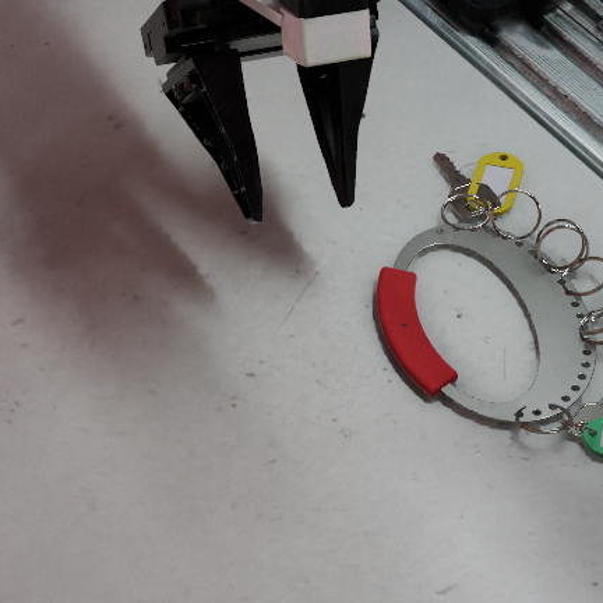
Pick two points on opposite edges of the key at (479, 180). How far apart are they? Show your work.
Real size ≈ 3.5 cm
Endpoints: (448, 180), (520, 180)
Size in the image = 520 − 448 = 72 px
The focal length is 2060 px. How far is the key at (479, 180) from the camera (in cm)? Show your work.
Depth = focal length × real size / size in the image = 2060 × 3.5 / 72 = 100.1 cm
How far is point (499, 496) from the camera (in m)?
0.86
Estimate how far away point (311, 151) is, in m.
1.03
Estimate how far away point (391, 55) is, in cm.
109.3
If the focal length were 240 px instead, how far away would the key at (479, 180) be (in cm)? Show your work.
Depth = focal length × real size / size in the image = 240 × 3.5 / 72 = 11.7 cm
